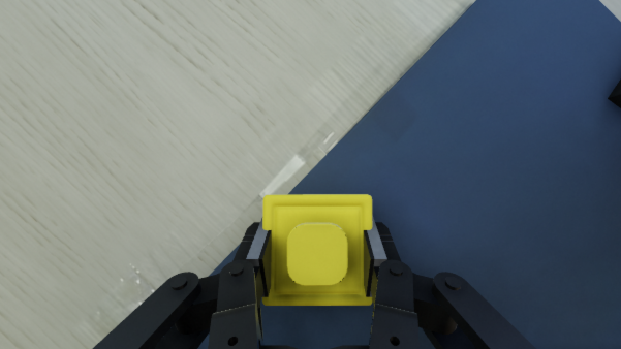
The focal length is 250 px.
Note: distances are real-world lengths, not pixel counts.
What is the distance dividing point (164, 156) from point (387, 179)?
6.13 inches

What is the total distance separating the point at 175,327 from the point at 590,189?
0.269 m

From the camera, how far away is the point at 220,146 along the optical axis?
0.588 ft

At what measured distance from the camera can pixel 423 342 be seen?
0.533 feet

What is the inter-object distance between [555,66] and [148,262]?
1.051ft

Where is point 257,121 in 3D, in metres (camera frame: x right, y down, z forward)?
(-0.036, -0.036, 0.180)

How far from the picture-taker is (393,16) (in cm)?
18.5

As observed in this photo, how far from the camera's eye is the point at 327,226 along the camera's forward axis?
105mm

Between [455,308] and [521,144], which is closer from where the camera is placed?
[455,308]

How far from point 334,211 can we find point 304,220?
0.048ft

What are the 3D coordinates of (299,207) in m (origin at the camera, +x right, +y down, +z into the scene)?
(-0.005, 0.016, 0.117)

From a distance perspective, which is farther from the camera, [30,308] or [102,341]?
[30,308]

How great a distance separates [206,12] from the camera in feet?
0.617

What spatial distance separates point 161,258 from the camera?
17.3 centimetres

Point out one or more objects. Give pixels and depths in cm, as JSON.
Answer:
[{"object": "yellow block", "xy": [316, 264], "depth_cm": 10.3}]

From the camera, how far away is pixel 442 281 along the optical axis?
0.272ft

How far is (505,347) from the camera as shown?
0.203 feet

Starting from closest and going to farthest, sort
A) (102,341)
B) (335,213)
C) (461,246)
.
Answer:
(102,341), (335,213), (461,246)
